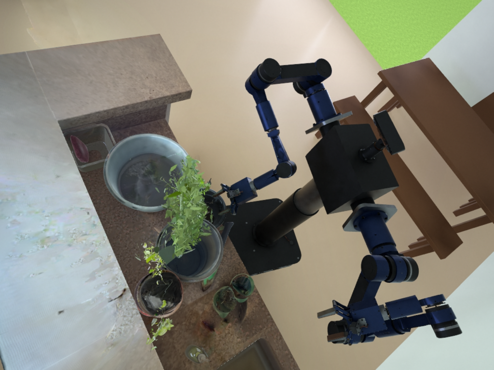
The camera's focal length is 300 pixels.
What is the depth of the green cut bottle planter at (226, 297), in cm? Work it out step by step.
Real size ≈ 10.7 cm
Edges: (215, 309), (233, 292)
Apparent size = √((233 − 215)² + (309 − 292)²) = 25 px
Depth = focal length × real size / apparent size = 300 × 10.7 / 25 = 128.4 cm
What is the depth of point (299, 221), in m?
1.628
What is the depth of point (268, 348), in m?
1.365
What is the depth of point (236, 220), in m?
2.067
